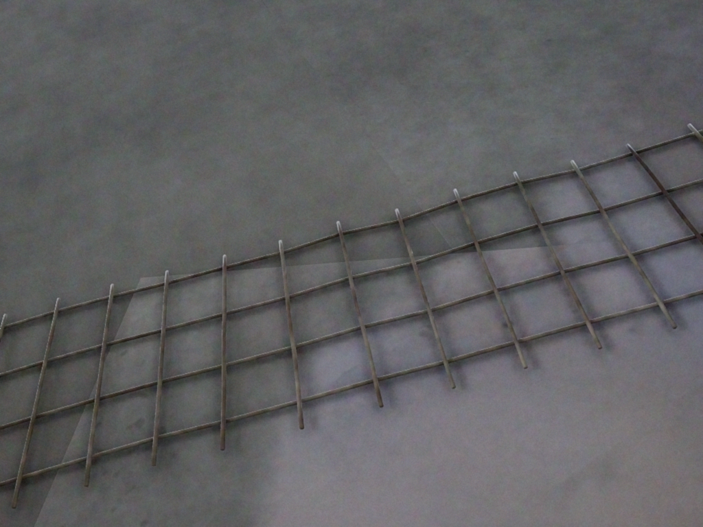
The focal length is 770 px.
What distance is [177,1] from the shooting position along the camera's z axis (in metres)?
1.175

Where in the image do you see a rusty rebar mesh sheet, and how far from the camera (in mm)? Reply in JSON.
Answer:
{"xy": [163, 332], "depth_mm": 657}

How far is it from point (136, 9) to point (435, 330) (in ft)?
2.764

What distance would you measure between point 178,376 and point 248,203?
8.50 inches

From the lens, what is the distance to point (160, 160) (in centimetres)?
86.5

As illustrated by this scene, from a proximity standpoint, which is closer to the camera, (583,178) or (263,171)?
(583,178)

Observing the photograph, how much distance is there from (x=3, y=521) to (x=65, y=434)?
76 millimetres

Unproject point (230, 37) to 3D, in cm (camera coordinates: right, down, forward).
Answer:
(-16.4, -30.6, 104.7)

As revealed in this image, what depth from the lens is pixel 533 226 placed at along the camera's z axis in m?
0.651

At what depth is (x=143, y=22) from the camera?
3.770ft

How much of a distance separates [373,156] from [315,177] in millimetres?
63

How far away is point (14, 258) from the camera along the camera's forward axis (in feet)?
2.613

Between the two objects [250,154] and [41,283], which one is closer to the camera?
[41,283]

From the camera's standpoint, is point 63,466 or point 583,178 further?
point 583,178

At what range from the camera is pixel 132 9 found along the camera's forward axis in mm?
1191

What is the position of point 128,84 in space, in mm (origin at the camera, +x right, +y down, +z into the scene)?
(-294, -236, 1017)

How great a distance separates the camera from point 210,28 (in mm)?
1081

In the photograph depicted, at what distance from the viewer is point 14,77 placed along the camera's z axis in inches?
43.81
